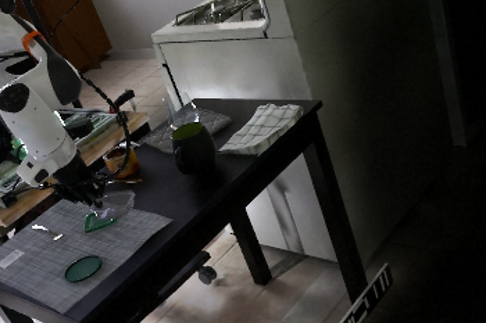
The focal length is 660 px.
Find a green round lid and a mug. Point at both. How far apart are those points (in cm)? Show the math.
Green round lid: at (86, 265), depth ≈ 147.9 cm
Mug: at (197, 136), depth ≈ 161.5 cm
Gap across the image ≈ 38.9 cm
Depth gap = 161.5 - 147.9 = 13.6 cm
Distance = sqrt(gap across the image^2 + depth gap^2) = sqrt(38.9^2 + 13.6^2) = 41.2 cm
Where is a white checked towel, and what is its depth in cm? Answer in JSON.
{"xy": [274, 117], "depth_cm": 175.1}
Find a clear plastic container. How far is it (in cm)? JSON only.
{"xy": [115, 201], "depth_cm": 156.3}
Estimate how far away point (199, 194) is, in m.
1.59
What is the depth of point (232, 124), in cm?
186.7
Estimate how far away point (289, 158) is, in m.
1.75
